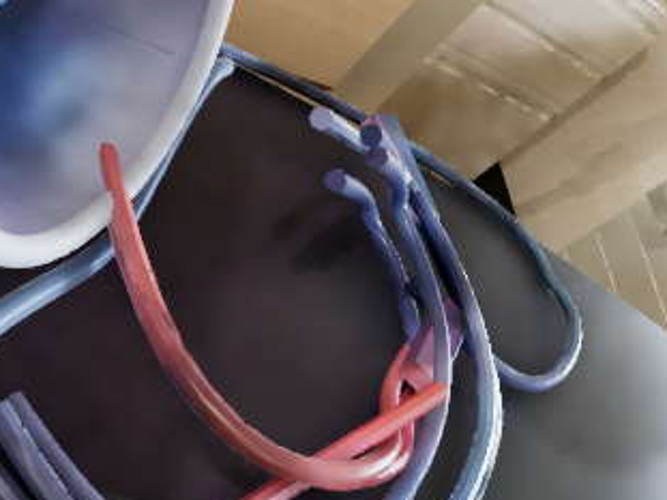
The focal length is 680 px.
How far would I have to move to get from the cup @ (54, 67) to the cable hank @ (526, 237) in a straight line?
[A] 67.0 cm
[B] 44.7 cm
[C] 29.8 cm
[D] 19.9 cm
D
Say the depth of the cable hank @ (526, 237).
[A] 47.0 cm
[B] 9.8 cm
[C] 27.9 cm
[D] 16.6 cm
C
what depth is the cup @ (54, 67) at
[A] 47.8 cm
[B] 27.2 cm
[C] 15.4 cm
C
